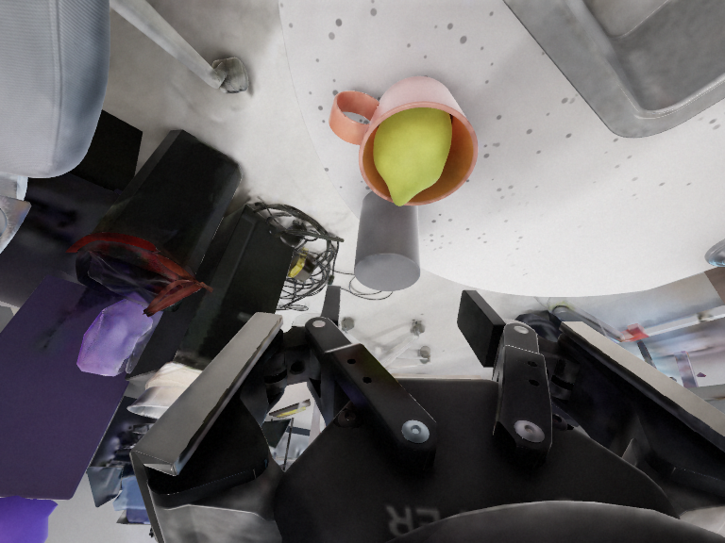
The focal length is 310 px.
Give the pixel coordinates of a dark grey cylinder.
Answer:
[383,263]

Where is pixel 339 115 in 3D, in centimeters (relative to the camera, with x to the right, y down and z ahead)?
(-1.1, -7.3, 14.6)

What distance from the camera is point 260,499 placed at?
6.4cm

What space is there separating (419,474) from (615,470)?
4.3 cm

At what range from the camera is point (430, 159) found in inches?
5.93

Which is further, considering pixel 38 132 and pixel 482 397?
pixel 38 132

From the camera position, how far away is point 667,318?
140.5 centimetres

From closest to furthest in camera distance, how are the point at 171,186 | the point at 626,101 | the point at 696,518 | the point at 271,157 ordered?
the point at 696,518 → the point at 626,101 → the point at 171,186 → the point at 271,157

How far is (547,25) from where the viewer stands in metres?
0.139

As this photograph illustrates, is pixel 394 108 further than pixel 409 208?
No

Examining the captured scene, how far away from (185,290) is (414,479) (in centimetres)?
68.9

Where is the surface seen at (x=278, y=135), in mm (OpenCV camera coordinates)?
(-219, -353, 806)

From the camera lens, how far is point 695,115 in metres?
0.166

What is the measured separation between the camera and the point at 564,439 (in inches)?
2.94

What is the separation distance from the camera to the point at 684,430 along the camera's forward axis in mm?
80

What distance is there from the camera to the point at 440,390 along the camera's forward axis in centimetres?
8.8

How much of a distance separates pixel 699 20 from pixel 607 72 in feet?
0.227

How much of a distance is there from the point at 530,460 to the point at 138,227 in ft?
2.502

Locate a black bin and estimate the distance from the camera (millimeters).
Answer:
(198, 181), 771 millimeters
